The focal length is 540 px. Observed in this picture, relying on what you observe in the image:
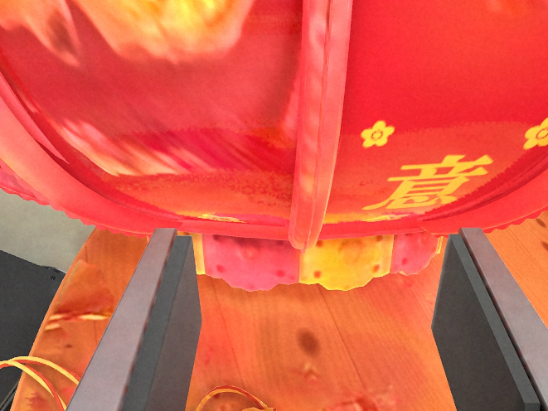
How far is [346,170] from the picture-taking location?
0.22 metres

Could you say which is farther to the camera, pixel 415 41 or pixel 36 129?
pixel 36 129

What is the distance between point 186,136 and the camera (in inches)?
8.57

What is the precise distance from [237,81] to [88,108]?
68 mm

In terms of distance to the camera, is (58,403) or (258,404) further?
(258,404)

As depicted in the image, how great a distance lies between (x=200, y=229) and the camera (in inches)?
13.31

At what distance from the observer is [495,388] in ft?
0.25

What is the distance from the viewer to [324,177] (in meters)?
0.20

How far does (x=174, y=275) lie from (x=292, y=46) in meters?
0.11

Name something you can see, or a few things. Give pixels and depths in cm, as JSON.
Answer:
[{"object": "tangled red yellow string", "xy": [16, 360], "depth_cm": 39.5}]

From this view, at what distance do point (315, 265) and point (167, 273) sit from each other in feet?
0.87

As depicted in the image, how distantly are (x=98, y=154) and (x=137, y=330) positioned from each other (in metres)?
0.18

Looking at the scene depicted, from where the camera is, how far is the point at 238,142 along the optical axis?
21.3 cm

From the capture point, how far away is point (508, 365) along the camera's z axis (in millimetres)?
72

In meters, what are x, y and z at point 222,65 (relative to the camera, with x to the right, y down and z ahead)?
(-0.018, -0.049, 0.191)

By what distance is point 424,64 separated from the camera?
190 mm

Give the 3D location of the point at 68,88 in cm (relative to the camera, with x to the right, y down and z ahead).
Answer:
(-8.1, -4.6, 21.5)

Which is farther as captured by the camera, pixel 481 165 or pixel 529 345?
pixel 481 165
